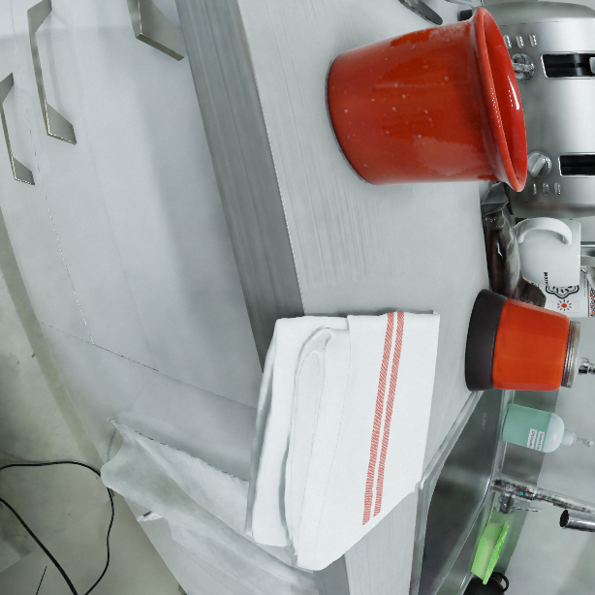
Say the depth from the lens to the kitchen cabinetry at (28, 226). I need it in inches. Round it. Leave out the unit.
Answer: 21
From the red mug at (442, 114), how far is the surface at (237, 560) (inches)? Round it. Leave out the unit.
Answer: 21
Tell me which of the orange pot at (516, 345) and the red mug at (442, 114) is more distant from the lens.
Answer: orange pot
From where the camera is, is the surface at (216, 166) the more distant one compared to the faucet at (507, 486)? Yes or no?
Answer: No
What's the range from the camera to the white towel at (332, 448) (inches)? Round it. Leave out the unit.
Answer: 7
